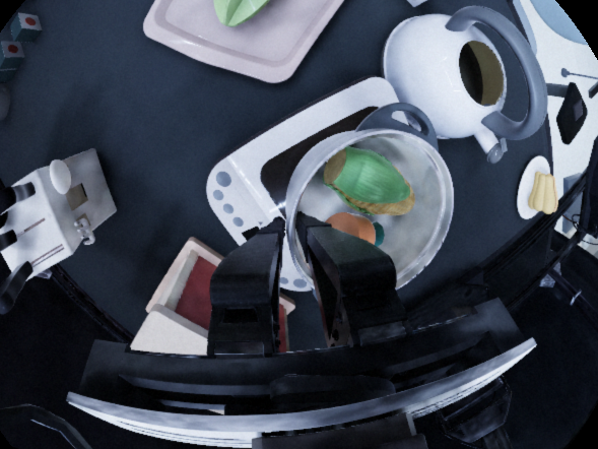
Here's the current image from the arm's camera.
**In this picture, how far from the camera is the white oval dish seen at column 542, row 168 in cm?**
22.7

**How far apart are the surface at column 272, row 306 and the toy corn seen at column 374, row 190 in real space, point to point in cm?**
8.8

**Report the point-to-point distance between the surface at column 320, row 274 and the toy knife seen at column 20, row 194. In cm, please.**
18.2

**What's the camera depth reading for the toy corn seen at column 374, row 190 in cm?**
14.0

